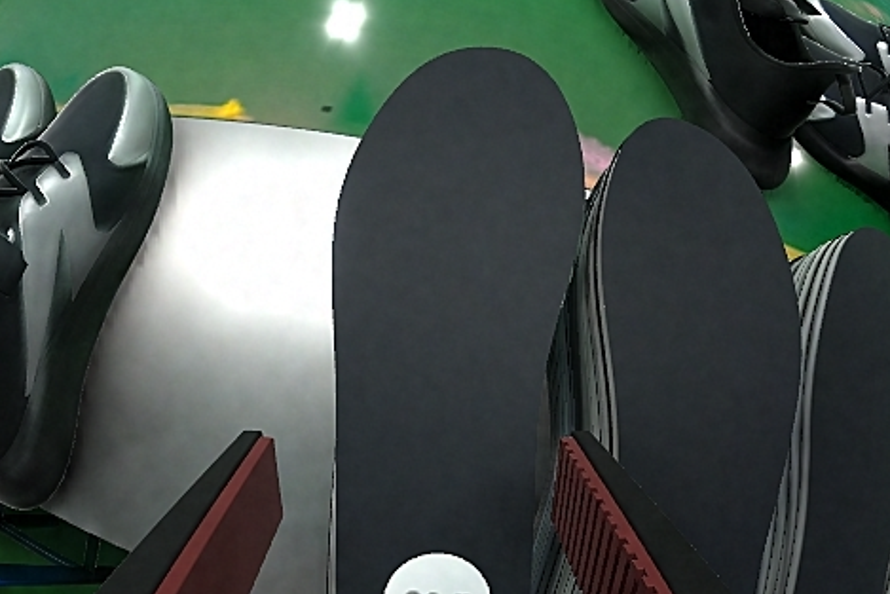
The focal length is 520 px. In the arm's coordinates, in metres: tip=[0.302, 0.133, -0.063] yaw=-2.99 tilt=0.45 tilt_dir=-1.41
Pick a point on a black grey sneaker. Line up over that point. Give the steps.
Black grey sneaker: at (746, 52)
Spot straight below the gripper: (417, 469)
Error right in the picture: about 0.183 m
Error up in the picture: about 0.213 m
Picture right, in the arm's axes = (cos(yaw), sin(yaw)) = (cos(-2.99), sin(-2.99)) = (-0.989, -0.151)
Picture up, in the arm's axes = (-sin(yaw), cos(yaw)) = (0.151, -0.989)
Move = error right * picture right + error up * picture up = 0.183 * (-0.989, -0.151) + 0.213 * (0.151, -0.989) = (-0.149, -0.238) m
New position = tip + move = (0.302, 0.133) + (-0.149, -0.238) = (0.153, -0.105) m
Distance to move = sqrt((-0.149)^2 + (-0.238)^2) = 0.281 m
Lined up before the move (within 0.02 m)? 0.281 >= 0.02, so no
